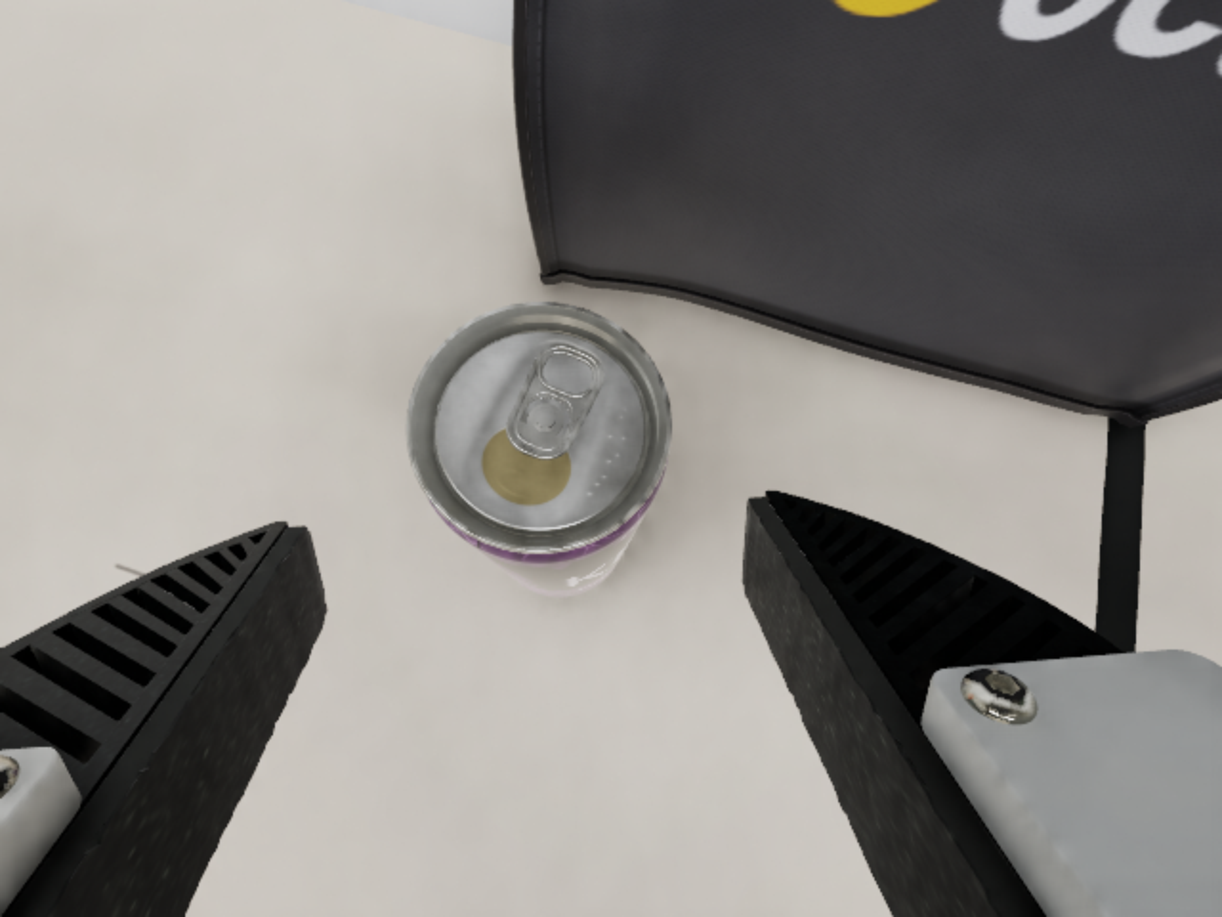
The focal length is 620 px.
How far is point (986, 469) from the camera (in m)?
0.29
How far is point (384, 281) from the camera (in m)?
0.30
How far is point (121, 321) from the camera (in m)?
0.29
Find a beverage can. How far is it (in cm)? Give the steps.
Position in the image: (545, 461)
Edge pixels: (435, 350), (645, 514)
Span in the image = sqrt((645 - 435)^2 + (514 - 350)^2) = 266 px
Real span ≈ 5.6 cm
Depth = focal length * real span / span in the image = 620 * 5.6 / 266 = 13.1 cm
